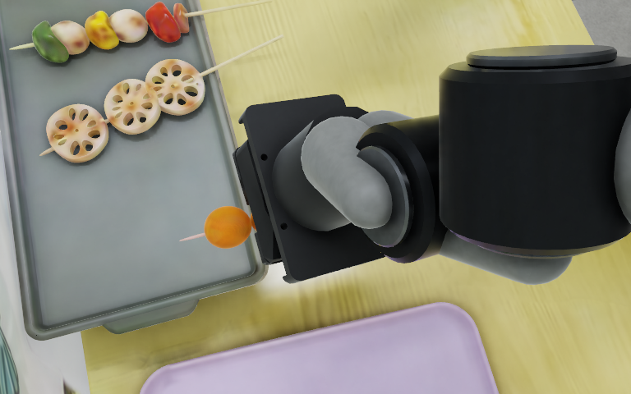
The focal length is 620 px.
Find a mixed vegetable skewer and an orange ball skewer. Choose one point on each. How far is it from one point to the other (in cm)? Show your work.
Mixed vegetable skewer: pixel (66, 40), depth ≈ 56.9 cm
Orange ball skewer: pixel (218, 231), depth ≈ 41.3 cm
Gap across the image ≈ 23.3 cm
Depth gap = 56.9 - 41.3 = 15.6 cm
Distance = √(gap across the image² + depth gap²) = √(23.3² + 15.6²) = 28.0 cm
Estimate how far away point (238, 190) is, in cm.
53.8
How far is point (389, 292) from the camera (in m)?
0.592
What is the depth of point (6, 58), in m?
0.581
